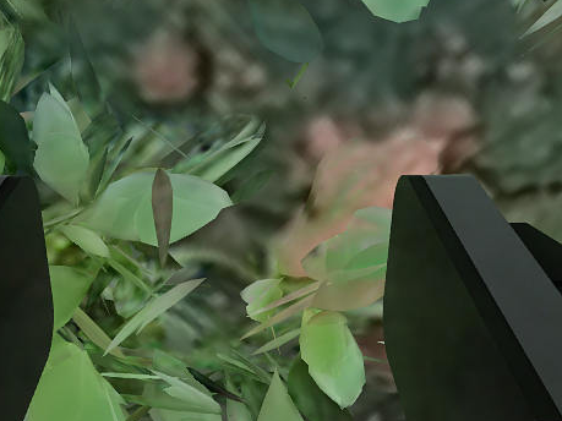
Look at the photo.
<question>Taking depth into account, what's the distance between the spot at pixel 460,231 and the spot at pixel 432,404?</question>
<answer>The distance separating the spot at pixel 460,231 and the spot at pixel 432,404 is roughly 1.5 centimetres.</answer>
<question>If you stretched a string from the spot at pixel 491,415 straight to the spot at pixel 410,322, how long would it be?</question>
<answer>The straight-line distance between the spot at pixel 491,415 and the spot at pixel 410,322 is 2.2 centimetres.</answer>
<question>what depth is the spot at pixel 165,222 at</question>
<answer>From the viewpoint of this photo, the spot at pixel 165,222 is 9.1 centimetres away.</answer>
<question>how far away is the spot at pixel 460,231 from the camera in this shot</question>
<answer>The depth of the spot at pixel 460,231 is 6.2 centimetres.</answer>
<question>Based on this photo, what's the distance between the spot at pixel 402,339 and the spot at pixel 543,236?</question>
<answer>Measured point to point, the spot at pixel 402,339 and the spot at pixel 543,236 are 1.7 centimetres apart.</answer>
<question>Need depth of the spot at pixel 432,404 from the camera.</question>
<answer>Measured from the camera, the spot at pixel 432,404 is 6.4 centimetres away.</answer>
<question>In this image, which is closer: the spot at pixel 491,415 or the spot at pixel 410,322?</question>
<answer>In this photo, of the spot at pixel 491,415 and the spot at pixel 410,322, the one closer to the camera is the spot at pixel 491,415.</answer>
